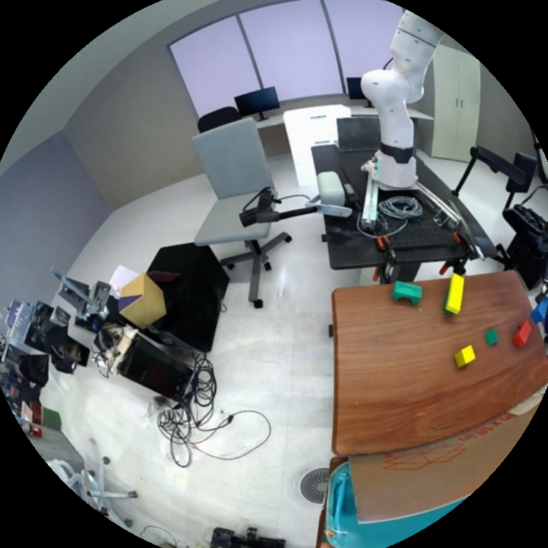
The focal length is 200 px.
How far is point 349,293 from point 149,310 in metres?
0.92

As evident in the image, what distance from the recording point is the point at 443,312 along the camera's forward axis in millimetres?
324

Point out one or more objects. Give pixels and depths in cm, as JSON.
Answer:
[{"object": "black computer", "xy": [159, 376], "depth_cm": 87.9}, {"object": "green arch block", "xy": [409, 292], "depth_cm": 34.7}, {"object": "chair", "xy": [239, 156], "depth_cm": 116.7}]

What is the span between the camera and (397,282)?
36.8 cm

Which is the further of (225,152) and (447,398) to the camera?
(225,152)

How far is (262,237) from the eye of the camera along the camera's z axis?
3.614ft

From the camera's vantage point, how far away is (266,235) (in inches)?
43.30

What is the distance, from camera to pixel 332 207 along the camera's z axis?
569 millimetres

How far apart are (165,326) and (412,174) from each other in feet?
4.10

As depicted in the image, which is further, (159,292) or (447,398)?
(159,292)

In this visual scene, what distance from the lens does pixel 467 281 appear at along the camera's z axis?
339 millimetres

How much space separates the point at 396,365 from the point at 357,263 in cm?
27.5

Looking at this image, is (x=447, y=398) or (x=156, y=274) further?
(x=156, y=274)

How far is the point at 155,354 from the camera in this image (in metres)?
0.86

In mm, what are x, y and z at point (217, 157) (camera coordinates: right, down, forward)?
(-381, -783, 1179)

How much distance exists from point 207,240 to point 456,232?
47.80 inches

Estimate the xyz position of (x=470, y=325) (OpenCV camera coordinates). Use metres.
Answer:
(0.421, 0.109, 0.282)

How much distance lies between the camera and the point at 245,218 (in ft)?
1.29
